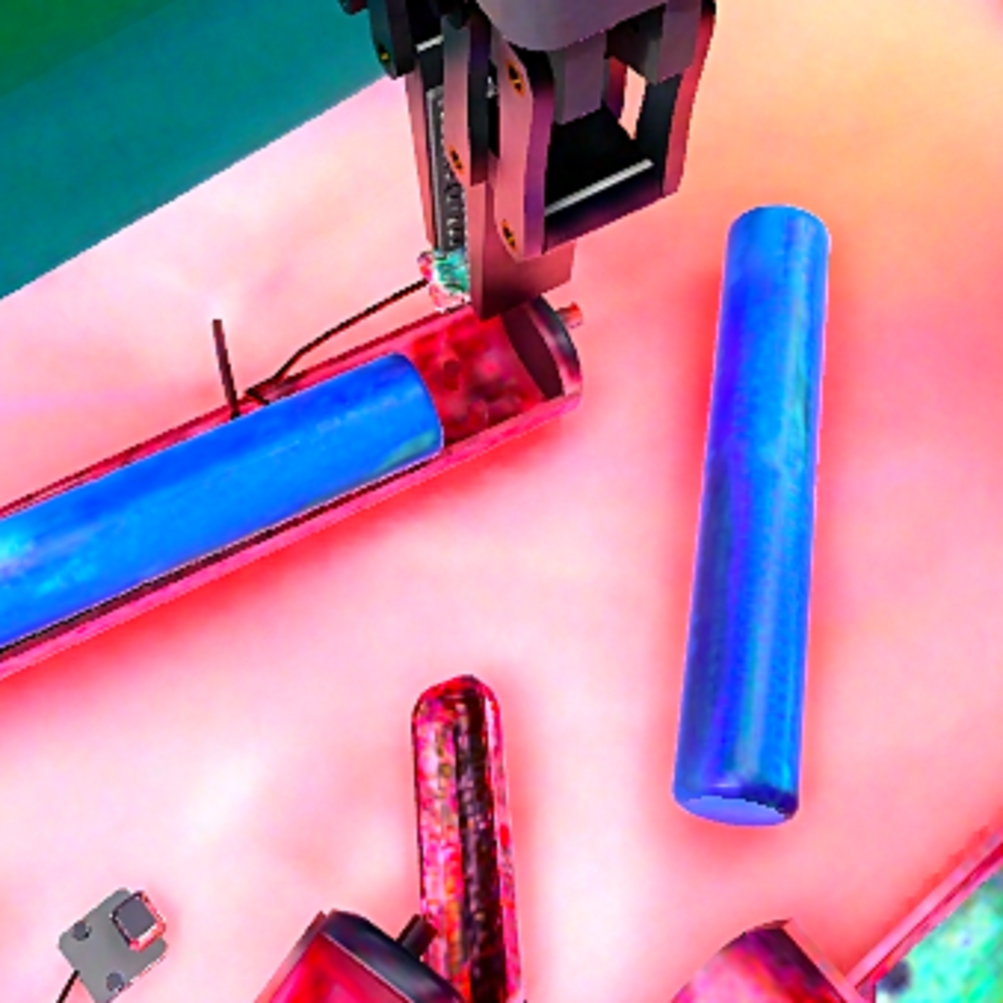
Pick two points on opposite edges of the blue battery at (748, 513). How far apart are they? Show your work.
Actual size ≈ 2.4 cm
Edges: (698, 511), (813, 517)
Apparent size = sqrt((813 - 698)^2 + (517 - 511)^2) = 115 px
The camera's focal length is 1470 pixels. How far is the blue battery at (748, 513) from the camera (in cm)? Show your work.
Distance from the camera = focal length * actual size / apparent size = 1470 * 2.4 / 115 = 30.7 cm
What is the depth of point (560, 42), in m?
0.209
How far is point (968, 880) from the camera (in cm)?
28.1
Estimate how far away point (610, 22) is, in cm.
21.1
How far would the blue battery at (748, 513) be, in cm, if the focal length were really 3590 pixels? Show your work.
Distance from the camera = focal length * actual size / apparent size = 3590 * 2.4 / 115 = 74.9 cm
